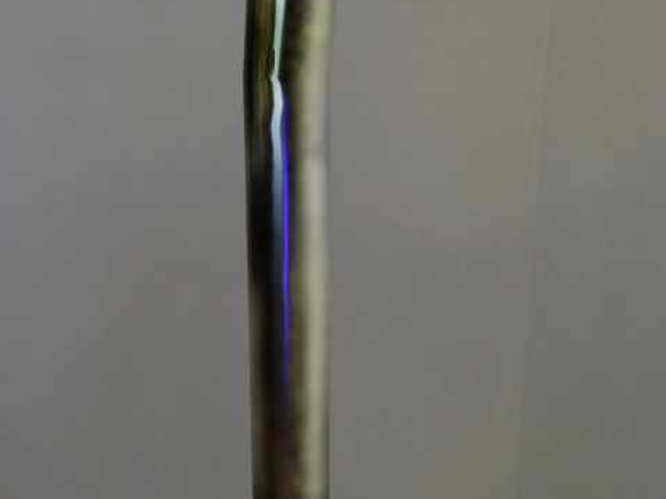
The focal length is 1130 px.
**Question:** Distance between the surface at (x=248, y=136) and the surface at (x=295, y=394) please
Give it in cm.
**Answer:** approx. 6.0 cm

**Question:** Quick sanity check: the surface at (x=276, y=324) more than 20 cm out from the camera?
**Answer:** yes

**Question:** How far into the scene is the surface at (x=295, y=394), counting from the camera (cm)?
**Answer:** approx. 25.7 cm

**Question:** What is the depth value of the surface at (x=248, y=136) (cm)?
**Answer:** approx. 24.1 cm

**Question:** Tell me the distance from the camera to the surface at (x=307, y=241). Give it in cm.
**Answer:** approx. 24.6 cm

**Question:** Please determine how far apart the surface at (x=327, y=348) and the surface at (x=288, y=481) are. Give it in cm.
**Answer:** approx. 3.3 cm

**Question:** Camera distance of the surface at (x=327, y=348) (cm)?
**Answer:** approx. 25.9 cm

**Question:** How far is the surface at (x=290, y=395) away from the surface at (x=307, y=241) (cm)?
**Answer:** approx. 3.7 cm

